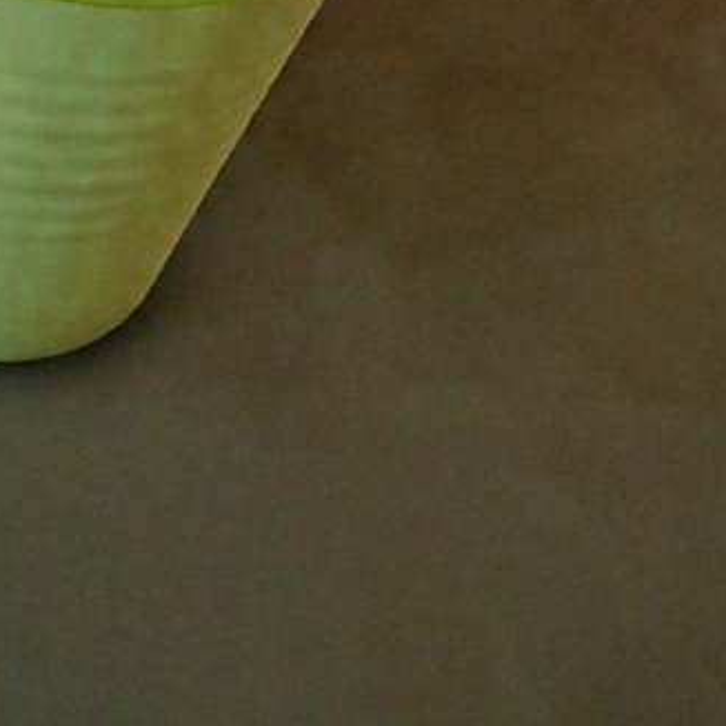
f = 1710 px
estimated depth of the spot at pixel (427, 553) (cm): 24.4
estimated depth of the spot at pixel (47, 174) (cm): 19.8
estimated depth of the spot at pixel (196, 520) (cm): 23.7
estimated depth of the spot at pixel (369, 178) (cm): 28.4
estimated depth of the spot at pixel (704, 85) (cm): 32.3
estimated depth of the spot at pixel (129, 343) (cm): 25.0
